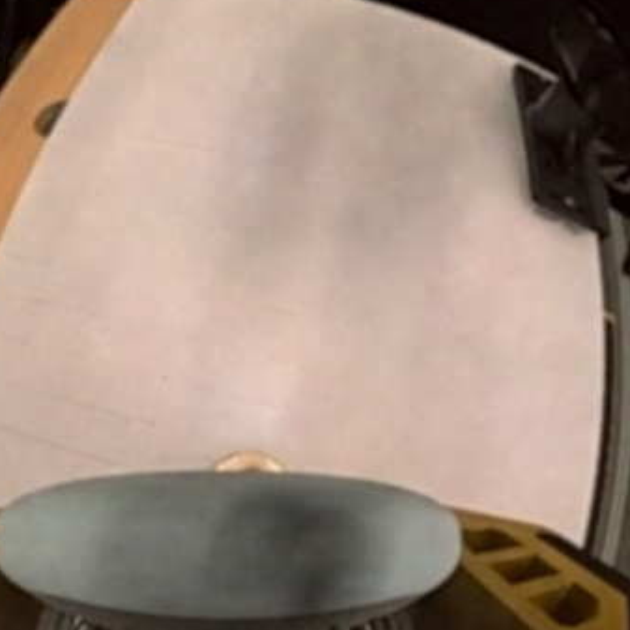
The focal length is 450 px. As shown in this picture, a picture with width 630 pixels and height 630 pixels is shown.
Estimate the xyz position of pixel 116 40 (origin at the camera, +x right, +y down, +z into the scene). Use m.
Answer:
(-0.170, -0.275, 0.353)

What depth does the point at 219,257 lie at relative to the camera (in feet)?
0.976

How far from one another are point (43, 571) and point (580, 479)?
37.9cm

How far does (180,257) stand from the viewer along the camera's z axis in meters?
0.292

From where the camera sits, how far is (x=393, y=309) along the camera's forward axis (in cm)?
31.2

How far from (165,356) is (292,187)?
0.155m

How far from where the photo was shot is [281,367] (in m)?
0.282

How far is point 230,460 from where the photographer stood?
15.8cm

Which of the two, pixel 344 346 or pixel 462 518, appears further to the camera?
pixel 344 346

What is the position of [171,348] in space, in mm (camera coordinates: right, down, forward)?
(-90, 20, 271)

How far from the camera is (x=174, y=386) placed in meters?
0.264

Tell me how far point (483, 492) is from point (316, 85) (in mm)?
351

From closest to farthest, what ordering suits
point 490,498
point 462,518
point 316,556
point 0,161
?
point 316,556
point 462,518
point 490,498
point 0,161

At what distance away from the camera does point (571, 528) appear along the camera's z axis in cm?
29.1

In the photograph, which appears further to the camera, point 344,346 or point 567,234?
point 567,234

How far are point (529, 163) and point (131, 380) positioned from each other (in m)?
0.386

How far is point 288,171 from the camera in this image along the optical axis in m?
0.332
